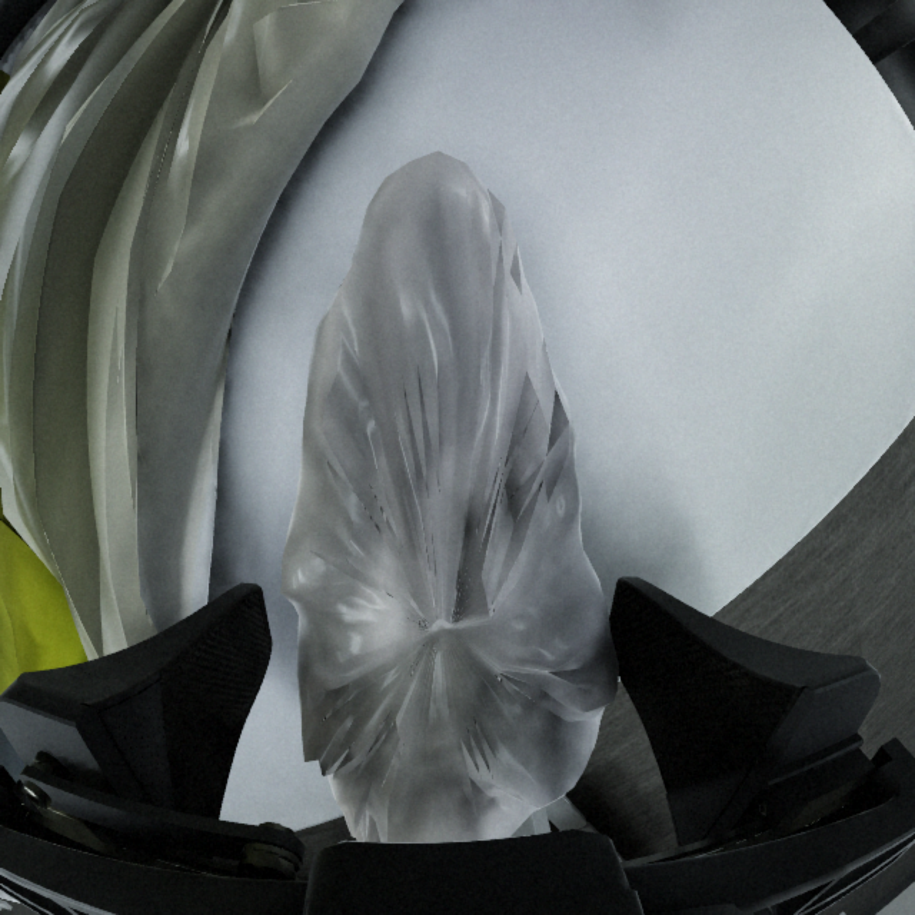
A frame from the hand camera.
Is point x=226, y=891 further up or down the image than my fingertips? down
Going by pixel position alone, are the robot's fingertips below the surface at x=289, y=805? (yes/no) no
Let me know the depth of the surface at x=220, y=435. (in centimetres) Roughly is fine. 13 cm
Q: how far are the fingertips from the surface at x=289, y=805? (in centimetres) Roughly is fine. 13 cm
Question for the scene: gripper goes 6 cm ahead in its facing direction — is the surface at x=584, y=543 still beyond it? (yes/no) no
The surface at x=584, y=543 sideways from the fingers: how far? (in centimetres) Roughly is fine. 5 cm to the right
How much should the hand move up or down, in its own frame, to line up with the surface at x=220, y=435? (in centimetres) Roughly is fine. 4 cm up
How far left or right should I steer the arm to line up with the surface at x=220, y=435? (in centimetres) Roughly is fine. 7 cm to the left
